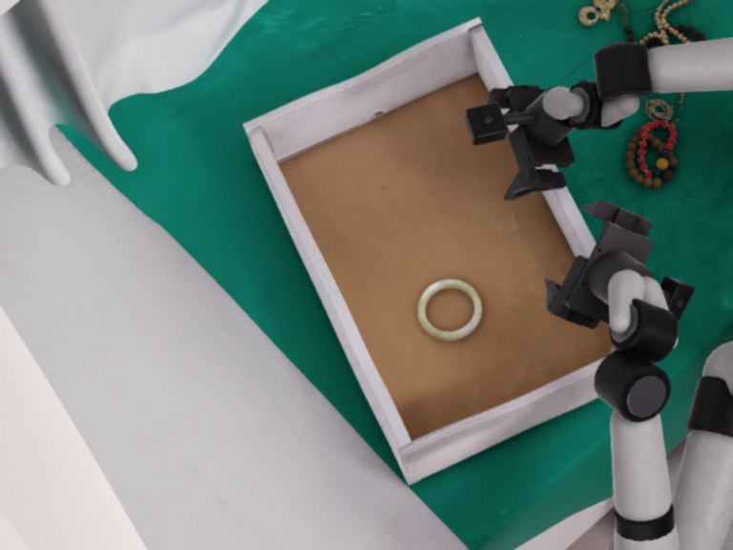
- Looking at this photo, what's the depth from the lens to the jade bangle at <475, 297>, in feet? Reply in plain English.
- In camera coordinates, the jade bangle at <475, 297> has a depth of 11.6 feet.
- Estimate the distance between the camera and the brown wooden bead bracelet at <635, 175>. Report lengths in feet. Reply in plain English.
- The z-distance from the camera to the brown wooden bead bracelet at <635, 175> is 11.8 feet.
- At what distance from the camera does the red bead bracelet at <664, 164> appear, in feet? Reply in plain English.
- The red bead bracelet at <664, 164> lies at roughly 11.7 feet from the camera.
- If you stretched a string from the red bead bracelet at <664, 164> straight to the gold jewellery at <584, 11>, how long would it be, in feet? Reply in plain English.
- The gold jewellery at <584, 11> lies at a distance from the red bead bracelet at <664, 164> of about 0.8 feet.
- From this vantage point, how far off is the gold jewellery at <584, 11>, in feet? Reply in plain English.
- The distance from the camera to the gold jewellery at <584, 11> is 12.1 feet.
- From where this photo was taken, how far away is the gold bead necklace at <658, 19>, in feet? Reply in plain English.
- Along the camera's viewing axis, the gold bead necklace at <658, 19> is 12.0 feet out.
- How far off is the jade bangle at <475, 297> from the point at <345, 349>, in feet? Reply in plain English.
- Going straight from the point at <345, 349> to the jade bangle at <475, 297> covers 0.6 feet.
